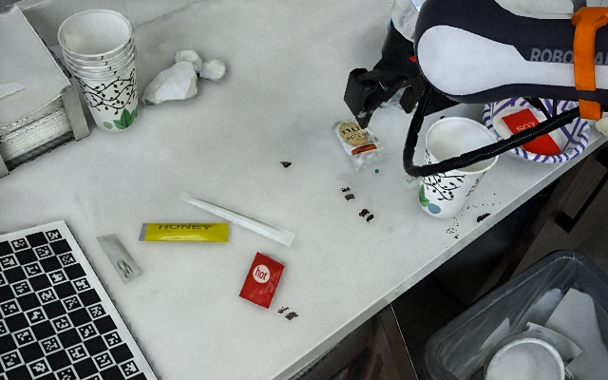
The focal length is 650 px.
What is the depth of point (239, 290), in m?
0.76
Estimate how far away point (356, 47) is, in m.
1.03
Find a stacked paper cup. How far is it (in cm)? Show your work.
Position in the image: (112, 35)
Endpoints: (57, 34), (132, 34)
Span in pixels = 132 - 57 = 75 px
Physical span ≈ 8.9 cm
Distance from the camera = focal length * physical span / span in pixels = 650 * 8.9 / 75 = 77.1 cm
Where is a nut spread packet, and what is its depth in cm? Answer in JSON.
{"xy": [367, 147], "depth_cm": 89.4}
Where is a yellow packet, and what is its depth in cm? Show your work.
Position in the image: (191, 229)
Endpoints: (140, 232), (227, 232)
Span in pixels = 227 - 140 = 87 px
Physical span ≈ 10.7 cm
Distance from the camera = focal length * physical span / span in pixels = 650 * 10.7 / 87 = 79.9 cm
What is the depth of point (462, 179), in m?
0.76
